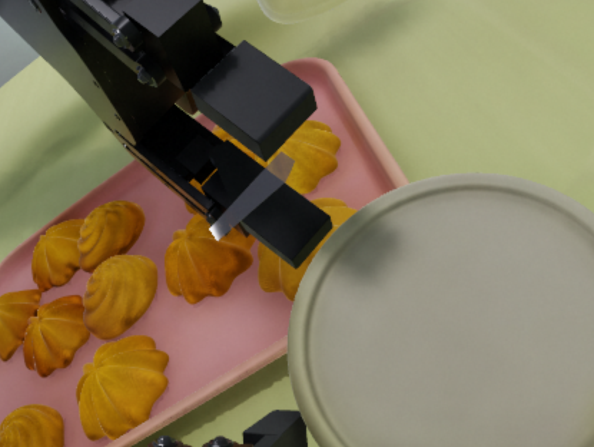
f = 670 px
Seen from the camera, the star cookie @ (50, 345) lies at a depth of 27.6 centimeters.
The distance from the camera to the swirl cookie @ (22, 439) is 24.0 centimeters.
As the crow flies, the swirl cookie @ (22, 439) to the surface at (404, 285) is 17.9 centimeters.
From where the picture was taken, the round grey jar lid @ (470, 275) is about 13.9 centimeters away.
The surface at (166, 227) is at a depth of 30.6 centimeters.
In camera coordinates, the surface at (22, 260) has a depth of 36.3 centimeters.
